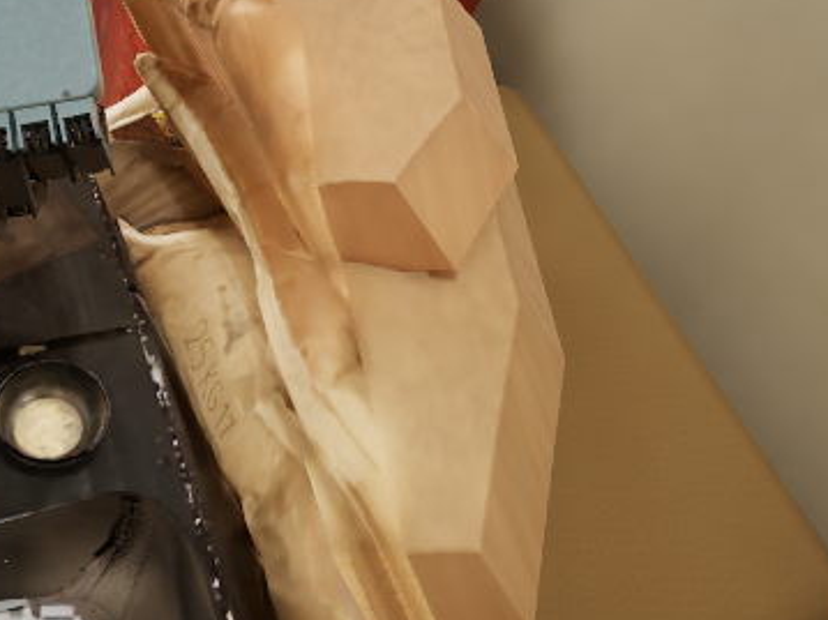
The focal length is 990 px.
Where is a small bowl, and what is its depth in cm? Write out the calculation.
Pixel: (68, 418)
Edge pixels: (9, 453), (89, 373)
Size in pixels = √((89 − 9)² + (453 − 373)²) = 113 px
Physical size ≈ 10.2 cm
Depth = focal length × physical size ÷ size in pixels = 990 × 10.2 ÷ 113 = 89.4 cm
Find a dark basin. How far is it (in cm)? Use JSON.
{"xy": [54, 547], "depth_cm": 73.8}
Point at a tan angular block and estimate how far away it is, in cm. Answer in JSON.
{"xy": [324, 109], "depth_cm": 87.2}
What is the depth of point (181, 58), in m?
1.072
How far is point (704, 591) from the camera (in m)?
1.076
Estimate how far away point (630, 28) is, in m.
1.466
